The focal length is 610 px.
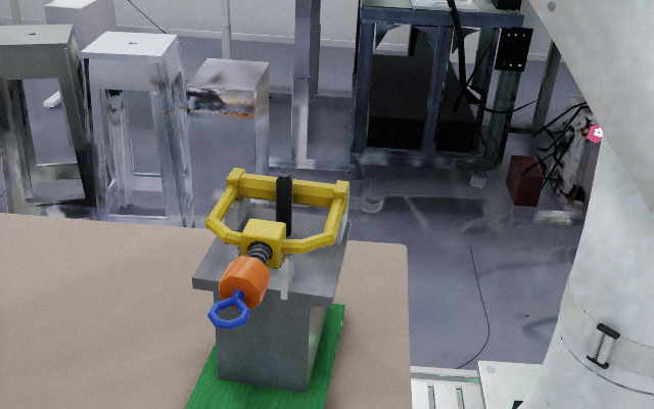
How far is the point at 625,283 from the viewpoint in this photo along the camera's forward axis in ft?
1.325

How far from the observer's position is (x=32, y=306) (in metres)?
0.551

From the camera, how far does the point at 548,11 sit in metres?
0.342

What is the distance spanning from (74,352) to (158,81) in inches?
56.57

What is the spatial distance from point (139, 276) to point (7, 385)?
6.16 inches

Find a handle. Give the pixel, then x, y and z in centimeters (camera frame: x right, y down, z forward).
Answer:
(243, 188), at (-6.5, -1.2, 47.3)

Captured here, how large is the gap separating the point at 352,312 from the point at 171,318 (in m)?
0.164

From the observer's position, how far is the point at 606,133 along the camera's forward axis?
1.095 feet

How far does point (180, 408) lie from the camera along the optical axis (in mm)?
460

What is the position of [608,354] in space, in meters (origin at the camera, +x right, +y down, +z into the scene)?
(0.197, 0.105, 0.426)

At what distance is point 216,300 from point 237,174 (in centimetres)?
10.2

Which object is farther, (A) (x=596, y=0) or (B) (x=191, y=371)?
(B) (x=191, y=371)

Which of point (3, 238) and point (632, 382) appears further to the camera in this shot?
point (3, 238)

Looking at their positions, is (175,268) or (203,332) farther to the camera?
(175,268)

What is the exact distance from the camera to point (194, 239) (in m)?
0.655

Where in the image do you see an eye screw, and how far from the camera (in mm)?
(242, 294), 365 mm

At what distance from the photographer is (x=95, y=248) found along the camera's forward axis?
2.072ft

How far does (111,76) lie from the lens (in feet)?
5.977

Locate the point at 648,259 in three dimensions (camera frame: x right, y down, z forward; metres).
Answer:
(0.210, 0.036, 0.397)
